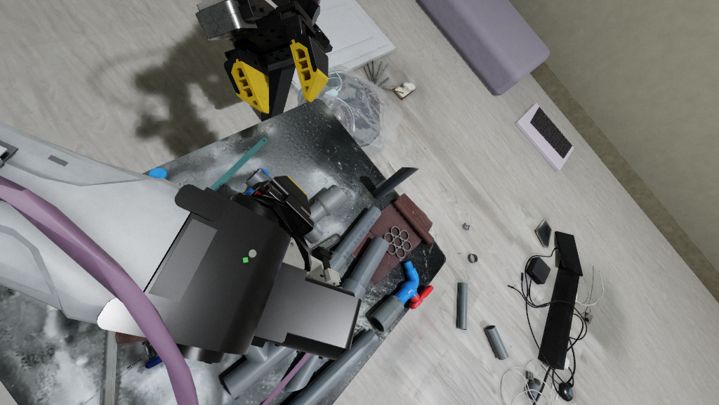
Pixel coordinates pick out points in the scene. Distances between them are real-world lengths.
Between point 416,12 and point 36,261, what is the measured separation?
1720 mm

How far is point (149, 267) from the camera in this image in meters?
0.11

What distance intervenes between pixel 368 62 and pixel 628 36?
1335 millimetres

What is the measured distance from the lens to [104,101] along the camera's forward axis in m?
0.70

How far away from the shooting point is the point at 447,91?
51.43 inches

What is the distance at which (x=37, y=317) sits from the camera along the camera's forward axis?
1.092 ft

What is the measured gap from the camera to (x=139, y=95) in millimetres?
735

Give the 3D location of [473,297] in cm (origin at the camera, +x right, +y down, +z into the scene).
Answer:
(39.0, 32.6, 95.2)

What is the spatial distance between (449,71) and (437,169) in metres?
0.60

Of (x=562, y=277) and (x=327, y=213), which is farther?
(x=562, y=277)

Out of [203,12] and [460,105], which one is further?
[460,105]

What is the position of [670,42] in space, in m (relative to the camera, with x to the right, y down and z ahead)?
(1.448, -0.743, 1.294)

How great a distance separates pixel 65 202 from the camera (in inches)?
3.96

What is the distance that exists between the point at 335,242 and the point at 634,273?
67.99 inches

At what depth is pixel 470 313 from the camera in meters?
0.92

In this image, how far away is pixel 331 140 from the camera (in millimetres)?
598

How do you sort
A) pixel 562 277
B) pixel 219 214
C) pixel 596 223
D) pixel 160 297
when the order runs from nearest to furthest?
pixel 160 297 → pixel 219 214 → pixel 562 277 → pixel 596 223

